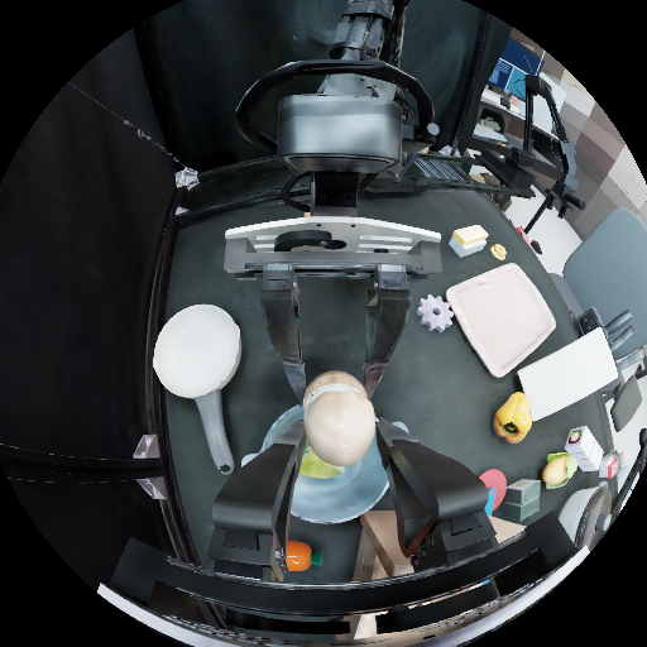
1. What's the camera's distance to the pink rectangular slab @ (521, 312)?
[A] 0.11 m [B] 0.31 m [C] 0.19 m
[B]
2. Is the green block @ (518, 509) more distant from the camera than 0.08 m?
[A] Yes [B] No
[A]
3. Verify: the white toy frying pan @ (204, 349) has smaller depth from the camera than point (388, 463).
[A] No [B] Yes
[A]
